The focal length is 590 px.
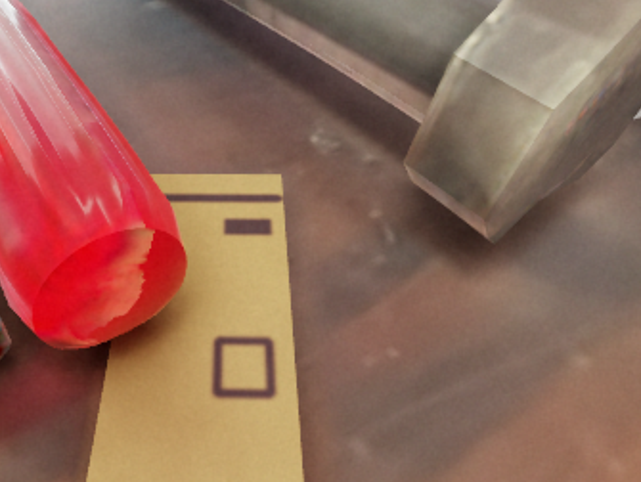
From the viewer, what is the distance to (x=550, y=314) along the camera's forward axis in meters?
0.118

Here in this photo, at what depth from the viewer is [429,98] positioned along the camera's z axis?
118mm

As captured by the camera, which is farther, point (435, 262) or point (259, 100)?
point (259, 100)

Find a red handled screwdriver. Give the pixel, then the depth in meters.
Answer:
(44, 152), 0.081 meters

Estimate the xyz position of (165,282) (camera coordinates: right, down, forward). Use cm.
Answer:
(-2.4, 0.6, 8.6)

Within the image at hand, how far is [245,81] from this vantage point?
0.494ft

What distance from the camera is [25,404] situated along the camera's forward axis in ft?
0.276

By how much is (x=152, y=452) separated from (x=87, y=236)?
1.30 inches

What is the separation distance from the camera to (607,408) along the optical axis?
4.19 inches

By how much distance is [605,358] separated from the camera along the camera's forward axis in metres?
0.113

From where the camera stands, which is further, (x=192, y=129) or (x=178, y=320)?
(x=192, y=129)

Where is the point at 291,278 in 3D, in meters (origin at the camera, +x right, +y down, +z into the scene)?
(-0.006, 0.007, 0.112)

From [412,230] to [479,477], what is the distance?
5.1 cm

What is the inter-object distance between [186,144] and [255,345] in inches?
2.19

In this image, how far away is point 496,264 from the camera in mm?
124

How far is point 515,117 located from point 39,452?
0.087 m

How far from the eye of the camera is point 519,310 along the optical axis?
0.384 feet

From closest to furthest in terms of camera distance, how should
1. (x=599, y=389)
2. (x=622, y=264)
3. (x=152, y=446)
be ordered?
(x=152, y=446)
(x=599, y=389)
(x=622, y=264)
